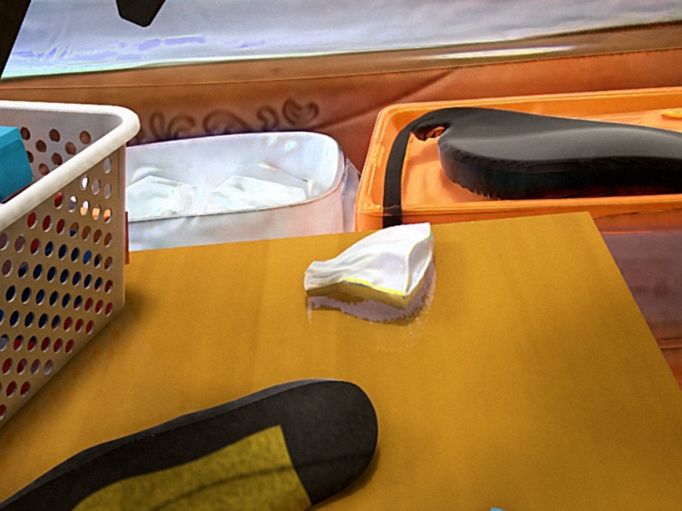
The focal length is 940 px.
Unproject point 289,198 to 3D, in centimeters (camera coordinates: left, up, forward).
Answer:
(4.9, 5.4, 88.6)

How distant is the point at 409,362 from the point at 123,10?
221 mm

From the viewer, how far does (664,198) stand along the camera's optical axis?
65.0cm

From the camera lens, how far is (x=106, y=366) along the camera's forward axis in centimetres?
51.0

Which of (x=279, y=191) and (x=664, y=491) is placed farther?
(x=279, y=191)

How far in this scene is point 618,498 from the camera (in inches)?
15.18

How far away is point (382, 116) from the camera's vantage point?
2.799 ft

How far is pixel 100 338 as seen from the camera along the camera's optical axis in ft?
1.76

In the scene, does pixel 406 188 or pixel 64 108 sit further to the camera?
pixel 406 188

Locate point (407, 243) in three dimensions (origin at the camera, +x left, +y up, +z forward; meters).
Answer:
(-0.039, 0.007, 0.552)

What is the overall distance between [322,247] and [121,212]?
0.13 m

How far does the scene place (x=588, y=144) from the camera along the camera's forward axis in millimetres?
668

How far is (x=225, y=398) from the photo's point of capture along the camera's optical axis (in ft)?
1.55

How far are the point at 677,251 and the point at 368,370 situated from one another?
0.966 ft

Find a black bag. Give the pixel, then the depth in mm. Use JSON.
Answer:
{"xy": [584, 164], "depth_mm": 634}

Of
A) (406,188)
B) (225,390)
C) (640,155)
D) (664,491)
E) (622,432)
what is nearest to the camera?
(664,491)

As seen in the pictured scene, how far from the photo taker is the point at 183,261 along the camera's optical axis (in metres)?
0.61
